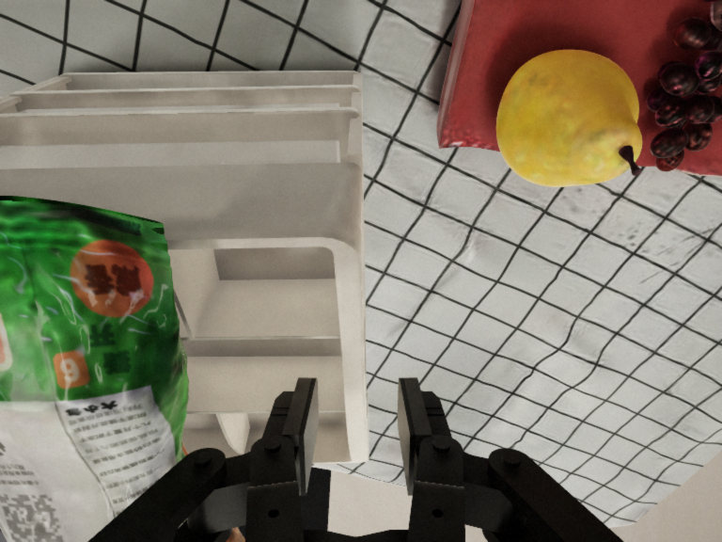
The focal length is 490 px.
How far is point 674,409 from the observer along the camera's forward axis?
535 mm

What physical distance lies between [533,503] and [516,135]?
0.695ft

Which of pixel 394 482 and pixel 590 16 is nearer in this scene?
pixel 590 16

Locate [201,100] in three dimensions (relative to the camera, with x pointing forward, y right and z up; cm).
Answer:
(29.8, -9.6, 10.3)

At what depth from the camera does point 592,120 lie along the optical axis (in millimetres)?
246

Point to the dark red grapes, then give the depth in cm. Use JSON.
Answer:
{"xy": [690, 34], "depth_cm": 27.9}

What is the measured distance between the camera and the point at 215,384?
0.227 m

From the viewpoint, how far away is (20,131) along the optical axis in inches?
9.69

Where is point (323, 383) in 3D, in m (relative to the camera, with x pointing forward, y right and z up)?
(0.227, -0.017, -0.052)

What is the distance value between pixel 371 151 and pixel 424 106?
0.167 feet

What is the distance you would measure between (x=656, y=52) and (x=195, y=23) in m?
0.297

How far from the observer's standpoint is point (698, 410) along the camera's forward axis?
0.531m

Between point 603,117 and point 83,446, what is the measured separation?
26.0cm

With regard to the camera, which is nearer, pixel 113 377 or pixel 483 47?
pixel 113 377

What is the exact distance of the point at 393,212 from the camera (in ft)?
1.338

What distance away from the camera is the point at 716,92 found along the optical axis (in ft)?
1.030

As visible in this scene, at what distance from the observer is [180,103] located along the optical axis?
29.9 centimetres

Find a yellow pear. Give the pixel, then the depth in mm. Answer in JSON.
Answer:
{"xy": [575, 105], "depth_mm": 254}

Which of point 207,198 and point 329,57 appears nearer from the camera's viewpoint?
point 207,198
